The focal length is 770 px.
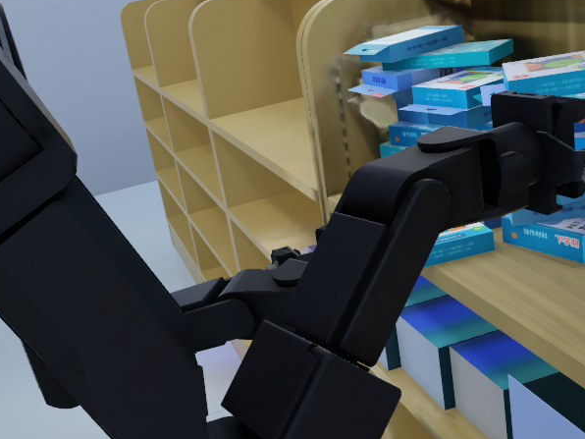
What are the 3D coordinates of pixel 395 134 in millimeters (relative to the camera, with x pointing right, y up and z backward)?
(160, 134, -1226)

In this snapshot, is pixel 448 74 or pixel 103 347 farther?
pixel 448 74

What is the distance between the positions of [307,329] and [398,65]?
678mm

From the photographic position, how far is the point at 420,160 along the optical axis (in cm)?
62.1

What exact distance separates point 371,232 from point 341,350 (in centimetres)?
9.2

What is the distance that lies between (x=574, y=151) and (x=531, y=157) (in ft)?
0.123

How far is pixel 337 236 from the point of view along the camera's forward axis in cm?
61.2

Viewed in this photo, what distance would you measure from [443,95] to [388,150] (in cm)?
18.9

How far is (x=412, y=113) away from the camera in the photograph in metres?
1.211

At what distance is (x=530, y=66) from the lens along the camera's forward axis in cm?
95.2

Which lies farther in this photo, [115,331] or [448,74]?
[448,74]

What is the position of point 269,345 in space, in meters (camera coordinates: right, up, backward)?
(-0.018, -0.097, -0.588)

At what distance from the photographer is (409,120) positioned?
1.224 metres

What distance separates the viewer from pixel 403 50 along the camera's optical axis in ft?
3.695

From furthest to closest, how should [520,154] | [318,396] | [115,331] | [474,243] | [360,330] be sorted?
[474,243]
[520,154]
[360,330]
[318,396]
[115,331]

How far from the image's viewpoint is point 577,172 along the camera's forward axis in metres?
0.634

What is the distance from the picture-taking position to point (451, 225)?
2.061 feet
